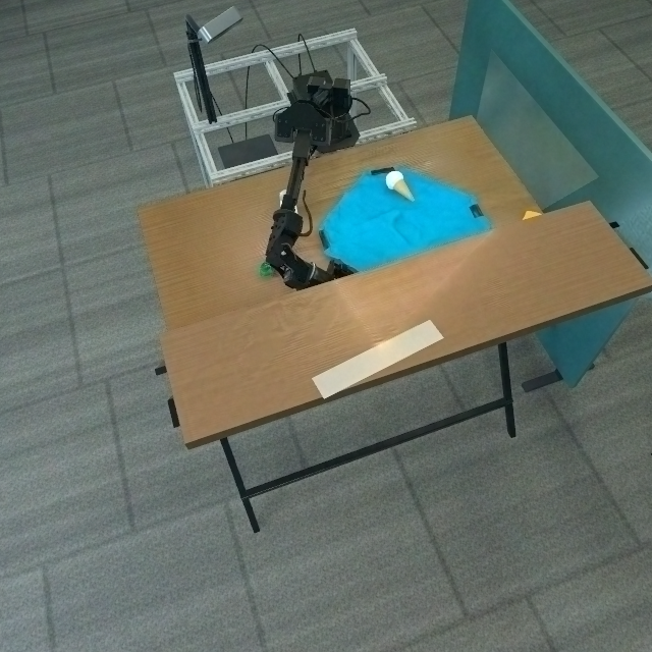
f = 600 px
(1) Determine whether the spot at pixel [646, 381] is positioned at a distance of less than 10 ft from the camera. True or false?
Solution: true
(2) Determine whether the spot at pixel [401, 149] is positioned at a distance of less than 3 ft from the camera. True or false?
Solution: false
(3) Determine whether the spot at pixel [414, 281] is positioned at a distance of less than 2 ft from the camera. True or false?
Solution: false
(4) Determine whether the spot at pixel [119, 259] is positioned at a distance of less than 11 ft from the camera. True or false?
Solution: true
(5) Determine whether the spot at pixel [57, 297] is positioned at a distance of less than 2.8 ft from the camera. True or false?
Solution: false
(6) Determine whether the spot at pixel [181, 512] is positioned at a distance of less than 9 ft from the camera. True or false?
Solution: true
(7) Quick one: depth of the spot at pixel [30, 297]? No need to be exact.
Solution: 7 ft
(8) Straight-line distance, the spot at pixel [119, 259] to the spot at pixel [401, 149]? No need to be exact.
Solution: 4 ft
